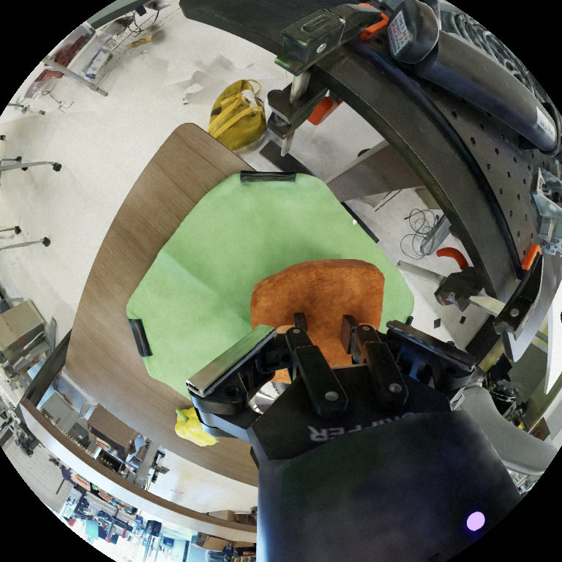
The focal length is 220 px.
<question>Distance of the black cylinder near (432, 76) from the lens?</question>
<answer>0.077 m</answer>
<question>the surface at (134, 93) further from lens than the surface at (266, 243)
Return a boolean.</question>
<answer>True</answer>
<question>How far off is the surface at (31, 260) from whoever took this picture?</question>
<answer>0.852 m</answer>
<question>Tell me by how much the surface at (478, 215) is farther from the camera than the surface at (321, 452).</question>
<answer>0.092 m</answer>
